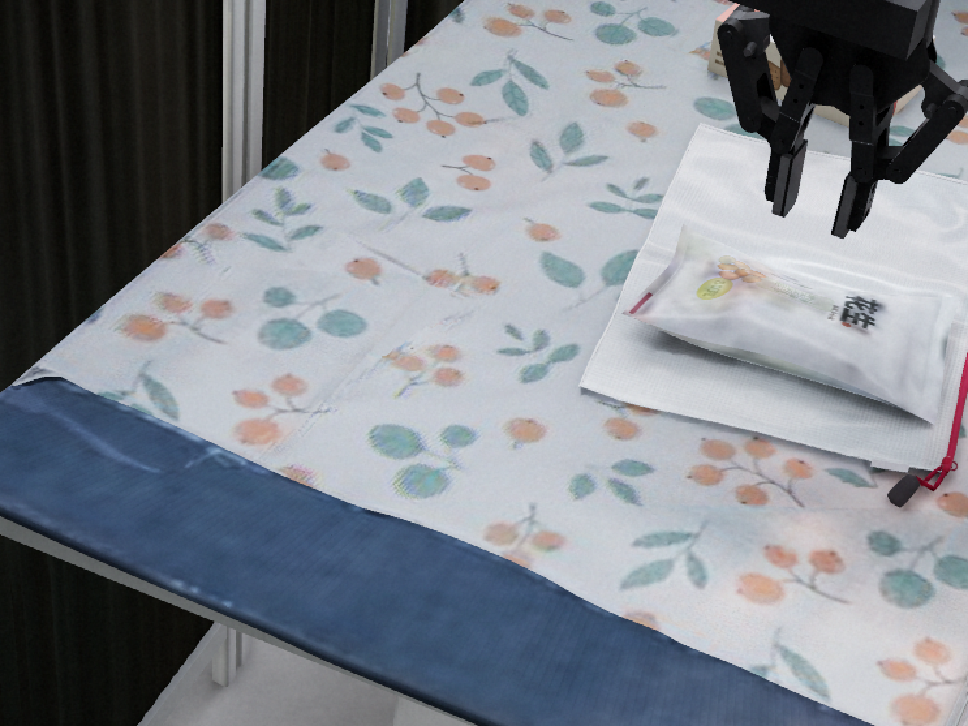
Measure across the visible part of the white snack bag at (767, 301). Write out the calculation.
True size: about 19.3 cm
Edge pixels: (667, 268), (944, 360)
Apparent size = sqrt((944 - 667)^2 + (360 - 268)^2) = 292 px
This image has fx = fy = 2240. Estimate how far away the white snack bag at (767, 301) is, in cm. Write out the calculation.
Depth = focal length * true size / apparent size = 2240 * 19.3 / 292 = 148.1 cm
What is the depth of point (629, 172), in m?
1.632
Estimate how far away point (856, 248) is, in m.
1.588
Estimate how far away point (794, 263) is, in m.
1.566
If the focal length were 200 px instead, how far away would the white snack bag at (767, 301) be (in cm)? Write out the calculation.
Depth = focal length * true size / apparent size = 200 * 19.3 / 292 = 13.2 cm
